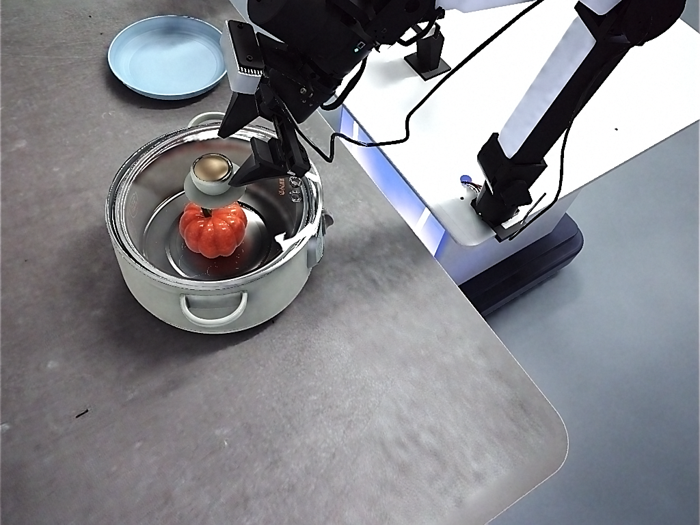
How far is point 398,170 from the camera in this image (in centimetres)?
90.2

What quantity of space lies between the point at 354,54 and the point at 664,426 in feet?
4.78

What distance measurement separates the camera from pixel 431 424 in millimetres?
692

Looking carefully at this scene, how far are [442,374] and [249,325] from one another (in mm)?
251

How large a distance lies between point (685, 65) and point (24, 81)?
45.88 inches

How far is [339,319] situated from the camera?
751 mm

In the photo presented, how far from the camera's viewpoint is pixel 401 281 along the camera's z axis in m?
0.79

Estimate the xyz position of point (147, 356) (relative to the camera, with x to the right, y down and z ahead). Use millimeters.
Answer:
(-248, 115, 698)

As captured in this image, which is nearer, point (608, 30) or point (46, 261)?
point (608, 30)

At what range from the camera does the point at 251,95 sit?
601mm

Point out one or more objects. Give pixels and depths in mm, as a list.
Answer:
- blue plate (163, 59): 961 mm

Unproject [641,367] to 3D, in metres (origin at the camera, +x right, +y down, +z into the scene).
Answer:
(0.822, 0.296, 1.607)

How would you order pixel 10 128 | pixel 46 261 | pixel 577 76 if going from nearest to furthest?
1. pixel 577 76
2. pixel 46 261
3. pixel 10 128

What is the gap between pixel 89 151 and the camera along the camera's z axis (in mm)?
851

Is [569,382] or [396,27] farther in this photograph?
[569,382]

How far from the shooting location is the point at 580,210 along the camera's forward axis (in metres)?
1.88

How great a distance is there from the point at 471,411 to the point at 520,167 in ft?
1.03

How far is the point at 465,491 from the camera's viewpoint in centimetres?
65.5
